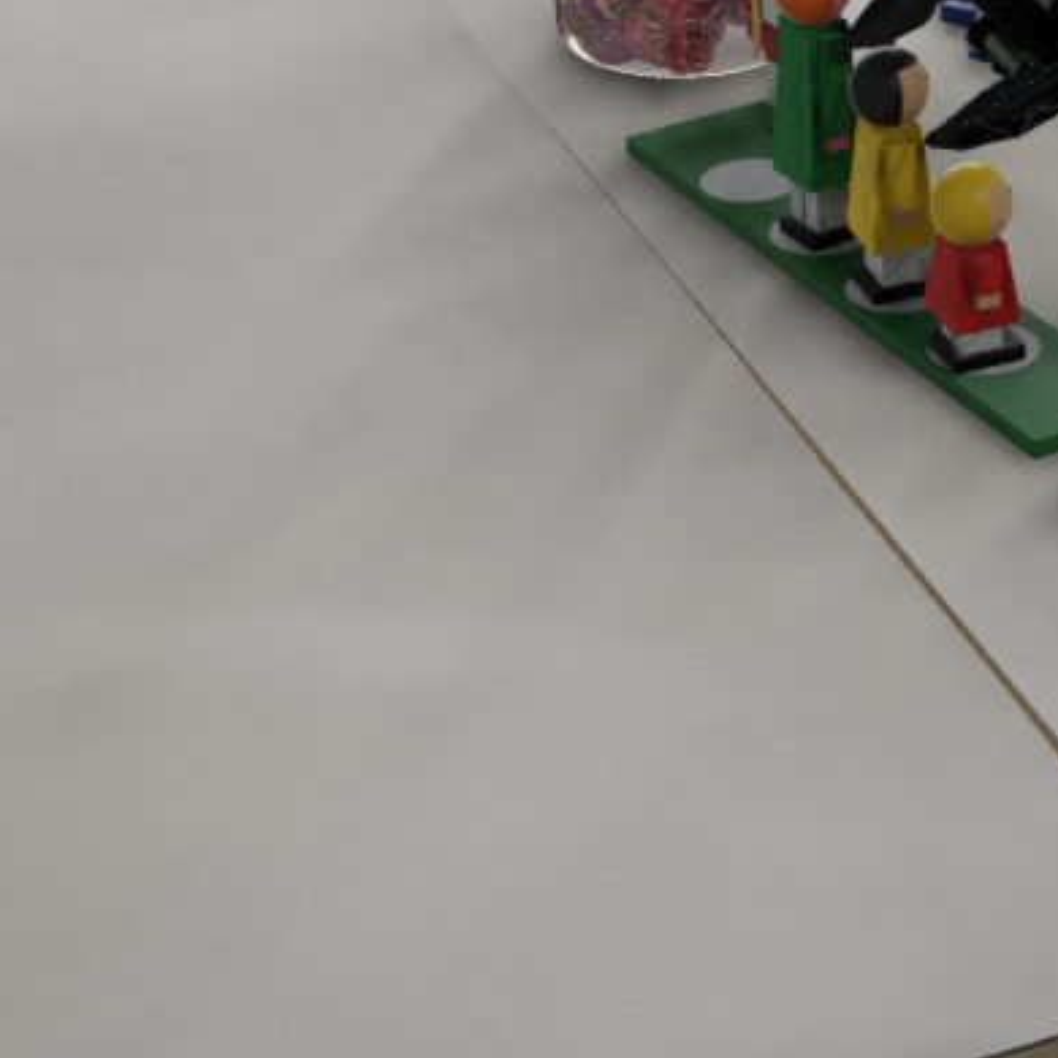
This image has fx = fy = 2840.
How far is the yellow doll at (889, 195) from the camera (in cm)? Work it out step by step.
Physical size ≈ 10.2 cm
Edges: (884, 46), (894, 303)
Apparent size = sqrt((894 - 884)^2 + (303 - 46)^2) = 257 px
Distance = focal length * physical size / apparent size = 2840 * 10.2 / 257 = 112.7 cm
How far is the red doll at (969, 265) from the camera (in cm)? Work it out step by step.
Physical size ≈ 8.0 cm
Edges: (962, 163), (978, 371)
Apparent size = sqrt((978 - 962)^2 + (371 - 163)^2) = 209 px
Distance = focal length * physical size / apparent size = 2840 * 8.0 / 209 = 108.7 cm
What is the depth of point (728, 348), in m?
1.127
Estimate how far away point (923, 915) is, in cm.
83.8
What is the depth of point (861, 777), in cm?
89.5
